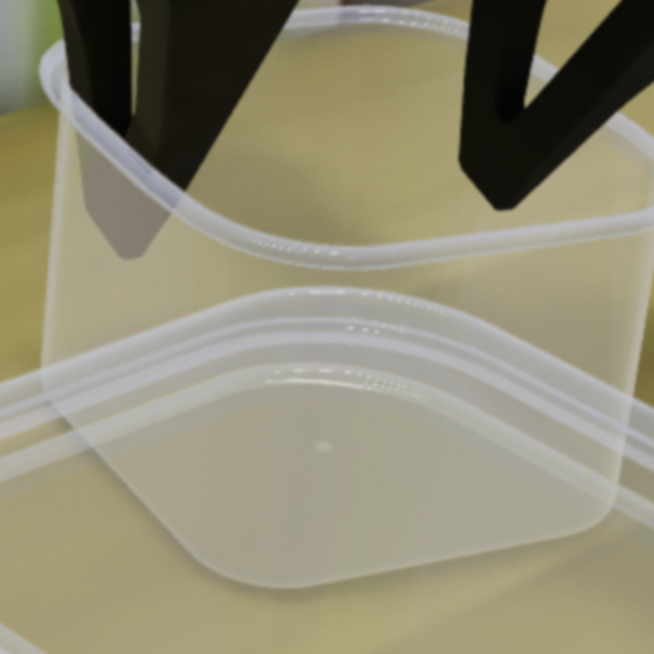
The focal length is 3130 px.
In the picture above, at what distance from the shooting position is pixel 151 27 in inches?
17.13

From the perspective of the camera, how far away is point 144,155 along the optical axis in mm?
465

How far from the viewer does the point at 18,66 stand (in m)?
0.627

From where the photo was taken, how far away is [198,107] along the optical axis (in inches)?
17.66

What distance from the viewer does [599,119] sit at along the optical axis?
50.3cm

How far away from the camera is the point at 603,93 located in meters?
0.495

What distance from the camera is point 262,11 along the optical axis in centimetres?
43.0

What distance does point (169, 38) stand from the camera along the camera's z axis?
42.9cm

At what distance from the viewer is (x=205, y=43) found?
432 mm
